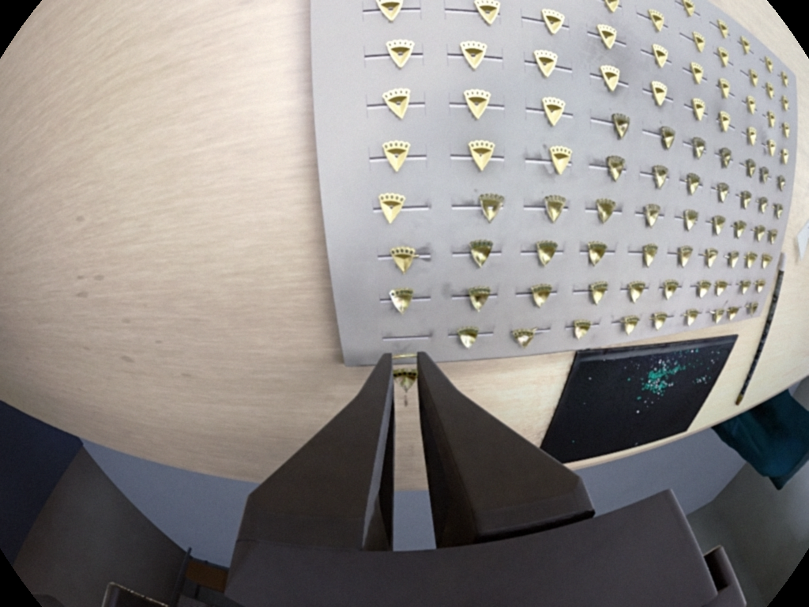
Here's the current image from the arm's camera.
Query: Determine the axial distance between the fingertips and the dark speckled rod. Report lengths in mm.
Result: 21 millimeters
Query: State the lateral offset of the black tray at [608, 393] with respect to the gripper tips. Report lengths in mm.
Result: right: 132 millimeters
Query: How far do you have to raise or lower the gripper, in its own frame, to point straight at the dark speckled rod? Report lengths in mm.
Result: down: 92 millimeters
